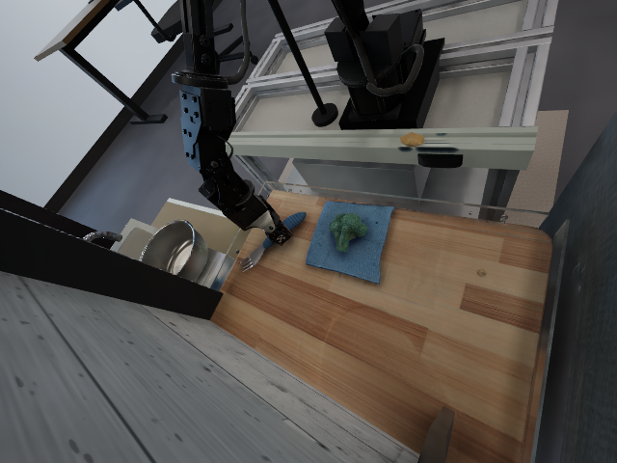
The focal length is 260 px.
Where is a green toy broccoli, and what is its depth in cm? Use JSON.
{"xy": [353, 230], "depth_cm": 33.8}
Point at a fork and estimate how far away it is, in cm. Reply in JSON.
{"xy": [256, 255], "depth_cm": 42.5}
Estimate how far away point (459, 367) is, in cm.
25.5
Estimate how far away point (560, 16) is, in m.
1.017
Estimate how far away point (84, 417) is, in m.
0.104
